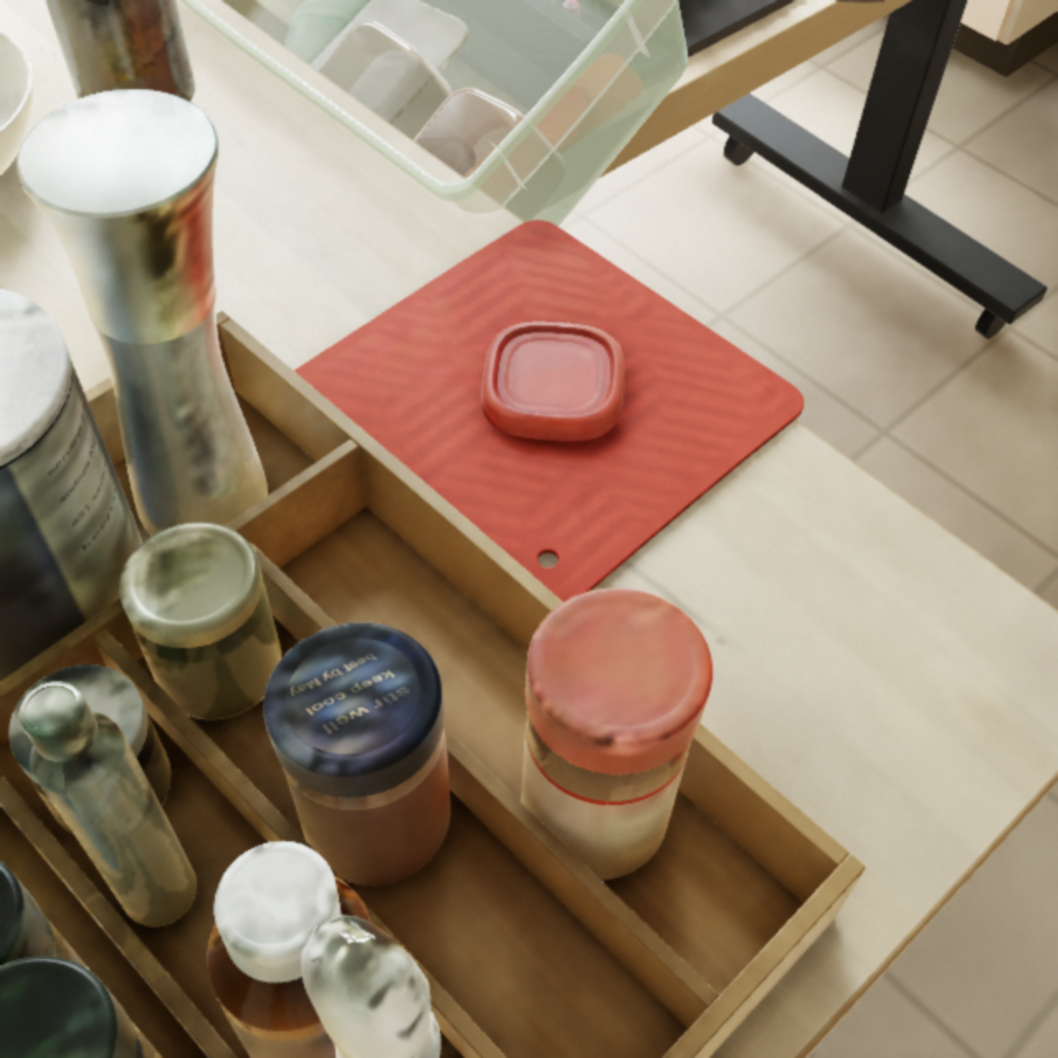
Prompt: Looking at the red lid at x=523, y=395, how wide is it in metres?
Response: 0.067

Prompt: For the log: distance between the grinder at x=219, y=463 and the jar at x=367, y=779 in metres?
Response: 0.186

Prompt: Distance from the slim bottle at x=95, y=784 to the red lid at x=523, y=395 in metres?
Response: 0.311

